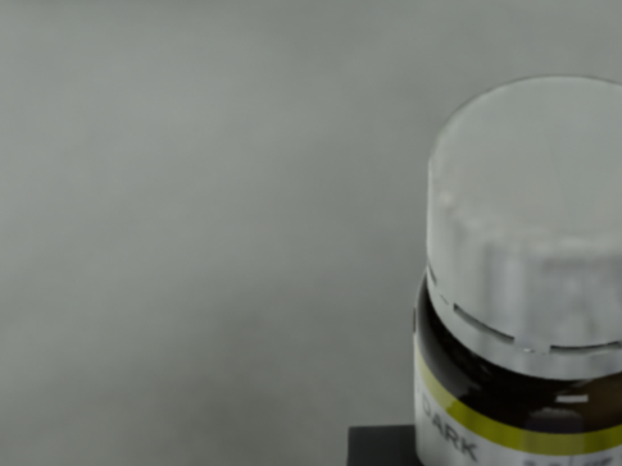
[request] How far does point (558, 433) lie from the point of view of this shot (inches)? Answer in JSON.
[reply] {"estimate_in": 3.5}
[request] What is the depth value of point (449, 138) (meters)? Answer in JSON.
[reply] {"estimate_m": 0.086}
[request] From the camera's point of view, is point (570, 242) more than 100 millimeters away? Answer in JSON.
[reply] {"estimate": false}
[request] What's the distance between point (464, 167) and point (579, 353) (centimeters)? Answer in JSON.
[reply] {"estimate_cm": 1.6}
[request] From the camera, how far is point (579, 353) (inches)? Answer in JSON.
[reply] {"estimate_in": 3.3}
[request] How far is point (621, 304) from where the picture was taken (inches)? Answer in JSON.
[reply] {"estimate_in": 3.2}
